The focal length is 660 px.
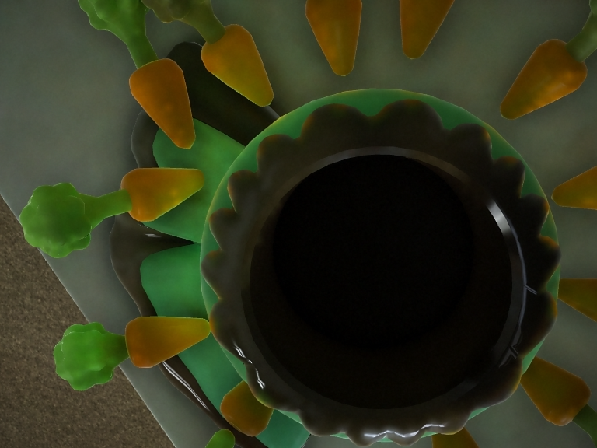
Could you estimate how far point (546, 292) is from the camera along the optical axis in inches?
6.42

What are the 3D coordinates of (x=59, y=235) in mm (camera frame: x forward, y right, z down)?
(179, -65, 3)

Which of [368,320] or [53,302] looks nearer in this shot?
[368,320]

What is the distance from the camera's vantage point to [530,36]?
225 millimetres

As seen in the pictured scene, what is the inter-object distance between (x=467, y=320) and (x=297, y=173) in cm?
7.2

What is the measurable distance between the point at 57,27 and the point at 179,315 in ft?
0.368

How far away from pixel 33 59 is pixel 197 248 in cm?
9.4

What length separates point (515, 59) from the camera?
22.7cm

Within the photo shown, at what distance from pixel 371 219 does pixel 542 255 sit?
0.061 metres

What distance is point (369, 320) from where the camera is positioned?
0.213 m

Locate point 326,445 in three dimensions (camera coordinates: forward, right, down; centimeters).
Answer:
(25.1, 1.1, 8.4)

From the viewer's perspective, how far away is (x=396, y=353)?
207mm

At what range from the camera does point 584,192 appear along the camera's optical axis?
0.194 m

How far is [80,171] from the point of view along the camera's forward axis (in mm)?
244

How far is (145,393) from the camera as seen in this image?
254 mm

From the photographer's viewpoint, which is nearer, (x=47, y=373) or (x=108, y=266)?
(x=108, y=266)

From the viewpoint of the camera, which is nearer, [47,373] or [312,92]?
[312,92]
